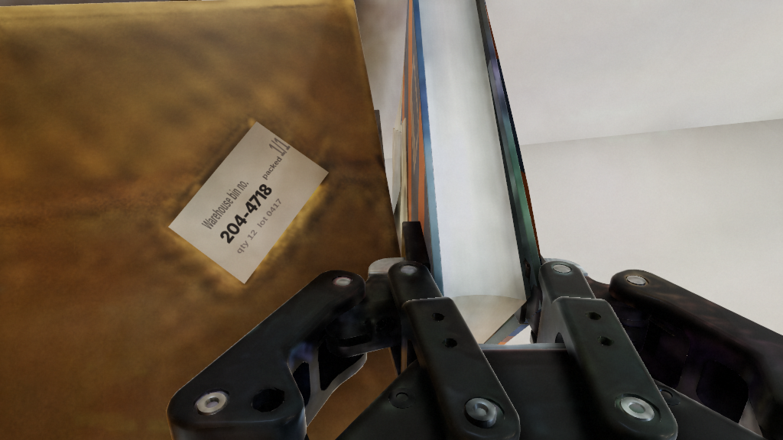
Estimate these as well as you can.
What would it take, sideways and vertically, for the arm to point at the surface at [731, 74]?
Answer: Right by 0.271 metres, up by 0.046 metres.
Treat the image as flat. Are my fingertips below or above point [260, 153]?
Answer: Below.
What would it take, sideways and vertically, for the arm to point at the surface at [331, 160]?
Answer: Left by 0.051 metres, up by 0.026 metres.
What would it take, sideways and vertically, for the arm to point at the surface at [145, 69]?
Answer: Left by 0.130 metres, up by 0.062 metres.
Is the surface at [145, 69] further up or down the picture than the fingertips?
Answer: Up.
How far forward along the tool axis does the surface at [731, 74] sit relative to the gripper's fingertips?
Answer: 0.242 metres.
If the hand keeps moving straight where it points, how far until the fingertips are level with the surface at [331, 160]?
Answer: 0.030 metres.
